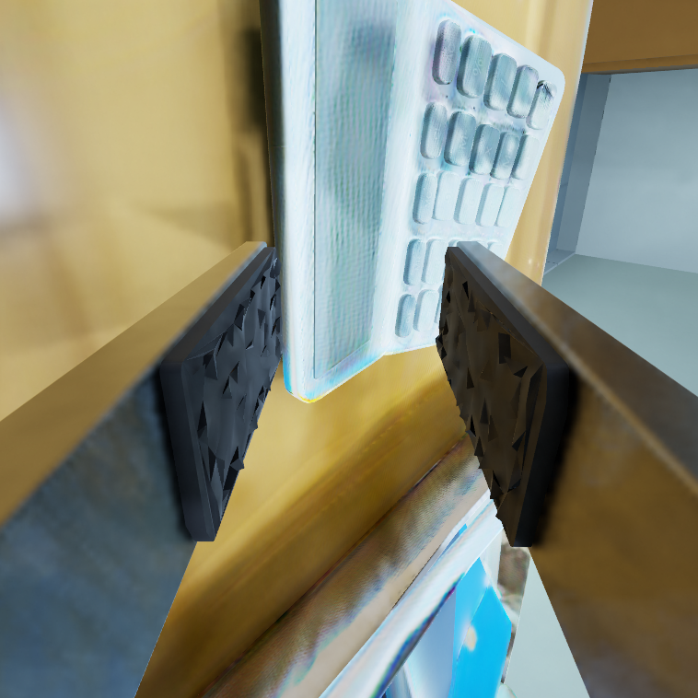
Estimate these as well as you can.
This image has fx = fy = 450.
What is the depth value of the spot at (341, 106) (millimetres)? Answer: Around 112 millimetres.
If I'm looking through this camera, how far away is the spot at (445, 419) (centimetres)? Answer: Around 27.1 centimetres.
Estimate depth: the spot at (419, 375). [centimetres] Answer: Around 23.0 centimetres.
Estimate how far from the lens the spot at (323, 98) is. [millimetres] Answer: Around 108 millimetres.
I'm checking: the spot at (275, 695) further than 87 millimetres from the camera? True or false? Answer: True.
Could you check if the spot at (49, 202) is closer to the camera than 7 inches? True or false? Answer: True.
